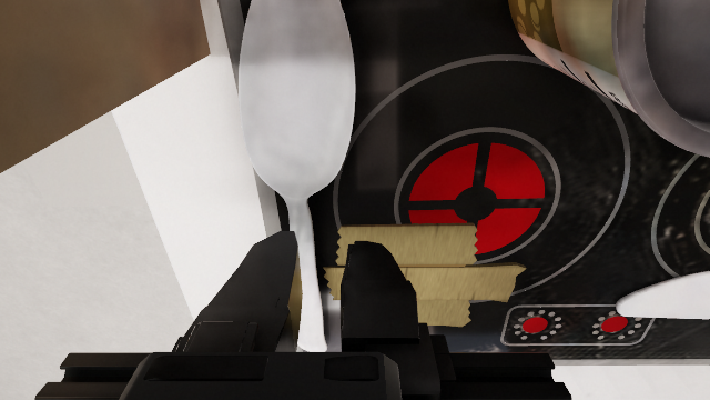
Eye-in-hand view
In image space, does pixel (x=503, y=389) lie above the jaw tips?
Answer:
no
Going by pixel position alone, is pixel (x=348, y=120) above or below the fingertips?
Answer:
above
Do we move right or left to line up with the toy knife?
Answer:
right
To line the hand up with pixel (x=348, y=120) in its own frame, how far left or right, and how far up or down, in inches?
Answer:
0.3 inches right and 1.4 inches up
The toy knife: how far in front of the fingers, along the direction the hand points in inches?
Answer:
1.1 inches
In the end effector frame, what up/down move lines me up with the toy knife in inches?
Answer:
1.7 inches down
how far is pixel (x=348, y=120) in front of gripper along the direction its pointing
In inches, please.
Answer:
0.8 inches
